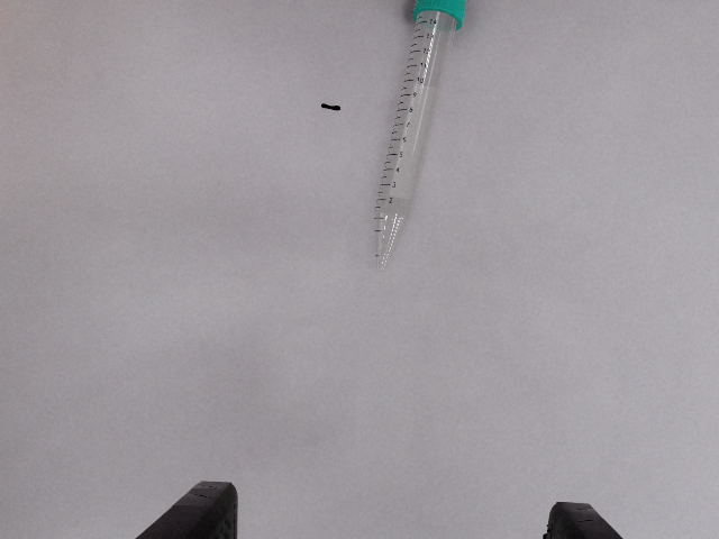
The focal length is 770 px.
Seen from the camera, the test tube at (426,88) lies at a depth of 30.7 cm.
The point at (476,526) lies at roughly 29.8 cm from the camera.
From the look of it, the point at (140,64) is 33.4 cm from the camera.
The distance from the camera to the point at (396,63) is 32.8 cm.
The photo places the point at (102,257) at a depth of 32.2 cm.
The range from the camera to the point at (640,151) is 31.7 cm.
